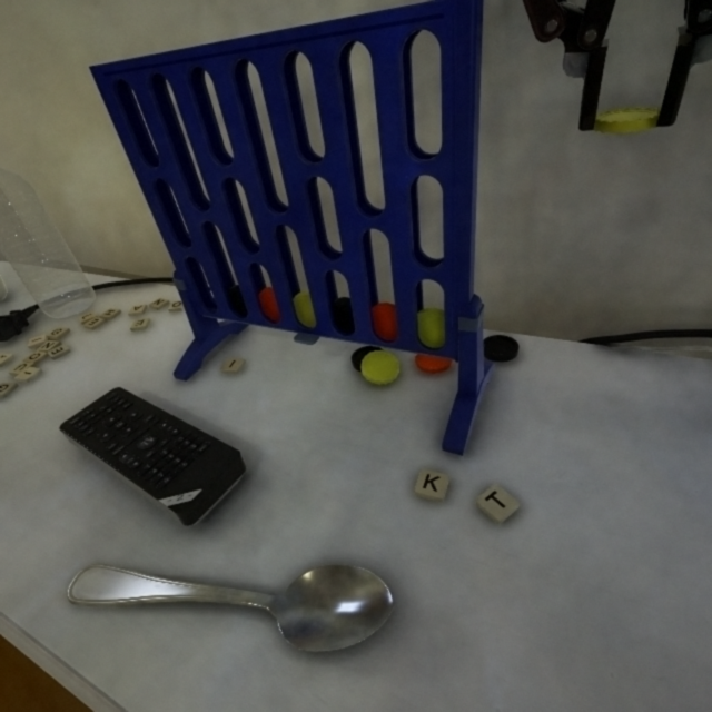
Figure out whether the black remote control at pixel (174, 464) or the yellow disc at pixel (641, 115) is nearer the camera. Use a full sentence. Comparing how far the yellow disc at pixel (641, 115) and the black remote control at pixel (174, 464) are from the camera, the nearer is the yellow disc.
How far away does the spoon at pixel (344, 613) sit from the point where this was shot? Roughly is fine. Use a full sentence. The estimated depth of the spoon at pixel (344, 613) from the camera is 9 inches.
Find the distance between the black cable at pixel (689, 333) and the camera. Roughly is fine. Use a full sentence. From the viewpoint of this photo, the black cable at pixel (689, 333) is 13 inches away.
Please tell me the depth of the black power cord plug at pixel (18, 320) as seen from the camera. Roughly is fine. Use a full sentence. In this image, the depth of the black power cord plug at pixel (18, 320) is roughly 21 inches.
